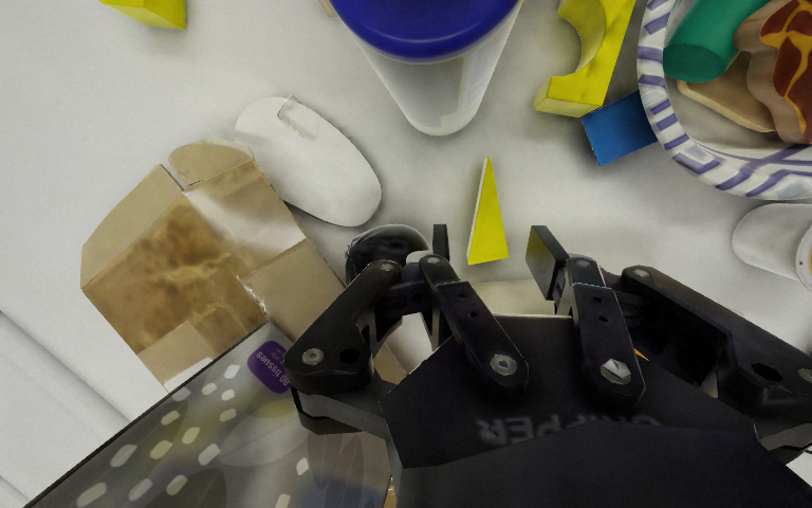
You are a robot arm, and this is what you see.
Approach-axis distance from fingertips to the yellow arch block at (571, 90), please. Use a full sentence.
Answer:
The fingertips would draw level with the yellow arch block at (571, 90) after a forward move of 3.4 centimeters.
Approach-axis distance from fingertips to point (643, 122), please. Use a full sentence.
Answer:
The fingertips would draw level with point (643, 122) after a forward move of 3.8 centimeters.
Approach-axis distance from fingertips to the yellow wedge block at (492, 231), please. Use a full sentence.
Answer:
The fingertips would draw level with the yellow wedge block at (492, 231) after a forward move of 1.5 centimeters.
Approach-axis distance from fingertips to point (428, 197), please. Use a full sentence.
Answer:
The fingertips would draw level with point (428, 197) after a forward move of 5.0 centimeters.
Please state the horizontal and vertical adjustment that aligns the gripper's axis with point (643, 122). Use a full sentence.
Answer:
The alignment correction needed for point (643, 122) in the gripper frame is 8.3 centimeters right and 5.5 centimeters up.
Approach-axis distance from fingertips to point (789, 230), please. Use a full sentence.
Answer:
The fingertips would draw level with point (789, 230) after a forward move of 0.6 centimeters.
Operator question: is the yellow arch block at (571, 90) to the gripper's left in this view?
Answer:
No.
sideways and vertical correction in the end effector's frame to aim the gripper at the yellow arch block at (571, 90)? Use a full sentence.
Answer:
To line the gripper up with the yellow arch block at (571, 90) in its own frame, it should move 4.0 centimeters right and 7.0 centimeters up.
